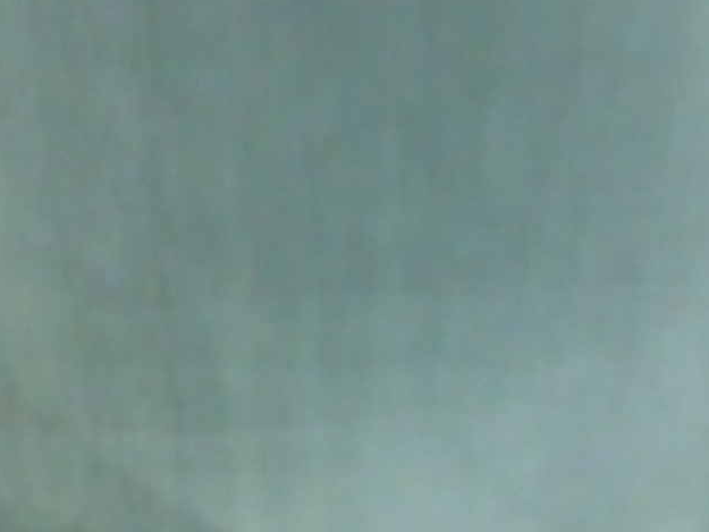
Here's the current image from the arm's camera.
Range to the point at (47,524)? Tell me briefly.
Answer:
About 0.076 meters from the camera.
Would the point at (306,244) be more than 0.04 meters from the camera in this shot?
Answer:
Yes.
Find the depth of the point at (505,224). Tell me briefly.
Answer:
0.062 meters or so.
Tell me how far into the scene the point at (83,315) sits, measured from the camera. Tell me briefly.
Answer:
0.067 meters or so.
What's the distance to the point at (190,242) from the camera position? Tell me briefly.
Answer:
Estimated at 0.064 meters.
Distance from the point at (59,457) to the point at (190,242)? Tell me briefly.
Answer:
Around 0.016 meters, point to point.
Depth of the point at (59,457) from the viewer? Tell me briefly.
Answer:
Estimated at 0.073 meters.
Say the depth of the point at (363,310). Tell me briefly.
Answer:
0.064 meters or so.
